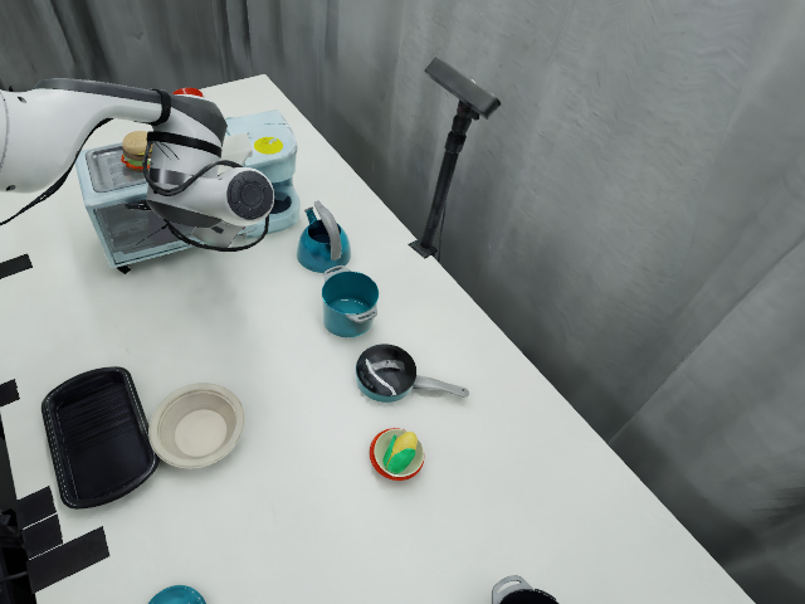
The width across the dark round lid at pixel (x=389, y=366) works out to 0.111 meters.
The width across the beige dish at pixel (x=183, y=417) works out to 0.158 meters.
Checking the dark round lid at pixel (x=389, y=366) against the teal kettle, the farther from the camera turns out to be the teal kettle.
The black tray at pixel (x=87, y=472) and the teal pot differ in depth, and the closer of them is the black tray.
